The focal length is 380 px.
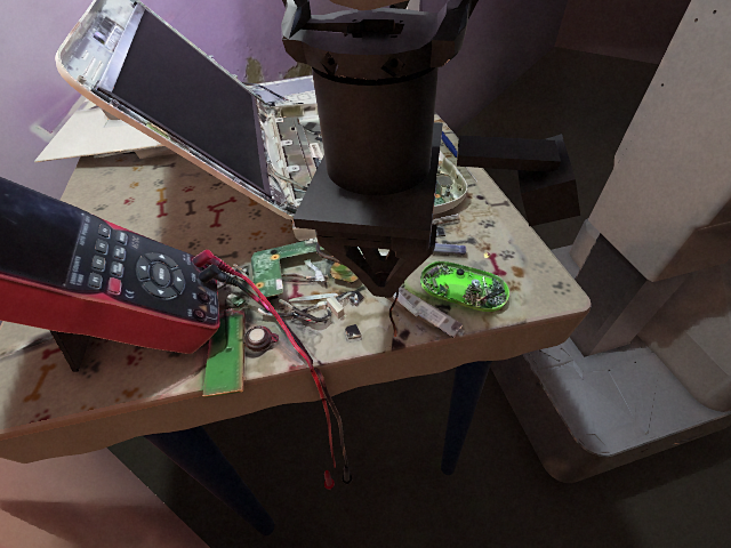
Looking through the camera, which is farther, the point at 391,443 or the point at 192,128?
the point at 391,443

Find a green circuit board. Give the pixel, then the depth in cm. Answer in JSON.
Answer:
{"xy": [224, 362], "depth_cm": 30.0}

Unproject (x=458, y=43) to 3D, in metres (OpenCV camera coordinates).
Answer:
(0.037, -0.090, 0.149)

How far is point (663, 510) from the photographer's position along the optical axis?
0.828 metres

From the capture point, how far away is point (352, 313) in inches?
13.04

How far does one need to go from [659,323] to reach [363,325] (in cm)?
77.5

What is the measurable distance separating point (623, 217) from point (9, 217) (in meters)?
0.745

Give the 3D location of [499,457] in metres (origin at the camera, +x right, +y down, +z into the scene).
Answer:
(0.329, 0.447, 0.921)

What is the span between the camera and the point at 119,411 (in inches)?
11.30

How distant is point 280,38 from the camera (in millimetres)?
895

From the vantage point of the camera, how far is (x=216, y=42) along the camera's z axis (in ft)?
2.566

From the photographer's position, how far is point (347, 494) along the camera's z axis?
88.7cm

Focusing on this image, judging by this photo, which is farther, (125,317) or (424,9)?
(424,9)

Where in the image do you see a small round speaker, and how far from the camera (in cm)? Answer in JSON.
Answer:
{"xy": [257, 340], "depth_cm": 30.7}

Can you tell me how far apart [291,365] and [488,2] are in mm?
1919

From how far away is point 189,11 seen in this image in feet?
2.355

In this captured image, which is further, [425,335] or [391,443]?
[391,443]

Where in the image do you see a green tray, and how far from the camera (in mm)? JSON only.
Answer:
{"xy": [447, 277], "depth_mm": 350}

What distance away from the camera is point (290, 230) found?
40.7 cm

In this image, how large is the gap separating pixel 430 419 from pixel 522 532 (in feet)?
0.999
